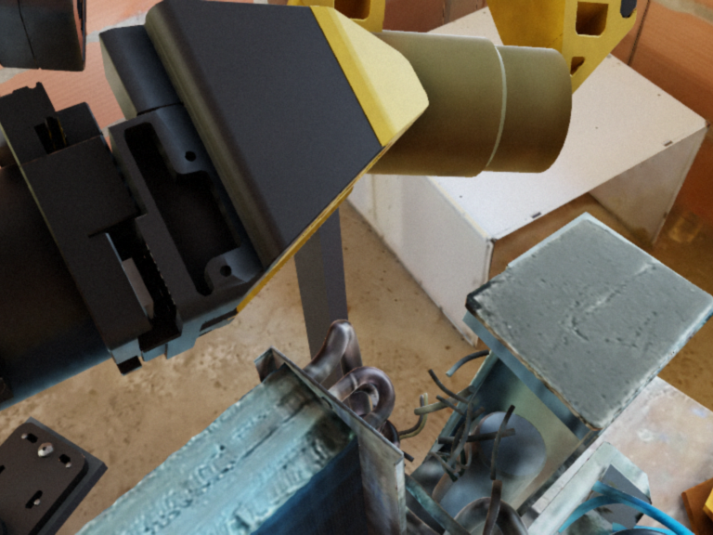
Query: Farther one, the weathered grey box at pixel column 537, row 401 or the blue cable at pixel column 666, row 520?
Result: The weathered grey box
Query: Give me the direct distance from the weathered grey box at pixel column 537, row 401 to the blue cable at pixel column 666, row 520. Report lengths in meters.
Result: Around 0.112 m
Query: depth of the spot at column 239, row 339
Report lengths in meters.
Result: Around 1.459 m
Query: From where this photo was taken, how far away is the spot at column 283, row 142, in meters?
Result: Around 0.153 m
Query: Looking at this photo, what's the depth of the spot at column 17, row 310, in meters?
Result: Around 0.164 m
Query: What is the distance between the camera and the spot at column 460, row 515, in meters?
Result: Around 0.379 m
